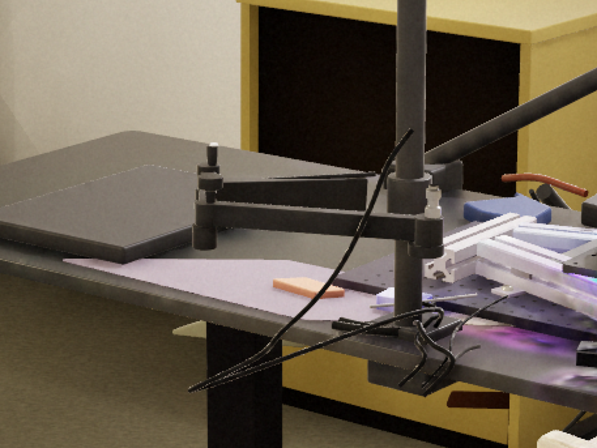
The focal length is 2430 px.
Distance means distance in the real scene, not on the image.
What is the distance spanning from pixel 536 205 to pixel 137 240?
1.713ft

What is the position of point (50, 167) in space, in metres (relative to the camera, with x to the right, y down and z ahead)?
(-0.342, -0.077, 3.354)

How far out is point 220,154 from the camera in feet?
11.242

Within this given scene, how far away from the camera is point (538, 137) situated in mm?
4111

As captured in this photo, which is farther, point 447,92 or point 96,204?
point 447,92

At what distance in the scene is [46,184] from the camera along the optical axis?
3264 millimetres

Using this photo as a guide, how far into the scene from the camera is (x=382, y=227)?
228.2cm

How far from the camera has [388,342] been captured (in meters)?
2.614

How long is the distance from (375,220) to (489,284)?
52.2cm

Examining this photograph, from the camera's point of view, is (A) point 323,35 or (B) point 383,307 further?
(A) point 323,35

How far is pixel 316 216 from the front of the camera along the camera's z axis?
229.7 centimetres

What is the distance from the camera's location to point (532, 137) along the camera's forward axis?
13.433 feet

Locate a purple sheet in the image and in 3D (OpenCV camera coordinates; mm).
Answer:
(173, 273), at (-147, 58, 2856)

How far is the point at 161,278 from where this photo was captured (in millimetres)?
2836

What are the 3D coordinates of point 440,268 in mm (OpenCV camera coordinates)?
(164, 51, 2788)

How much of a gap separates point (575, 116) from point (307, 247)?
1326 mm

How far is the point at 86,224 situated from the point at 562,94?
66.6 cm

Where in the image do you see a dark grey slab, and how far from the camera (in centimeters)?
(110, 225), 297.8 centimeters

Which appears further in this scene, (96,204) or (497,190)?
(497,190)
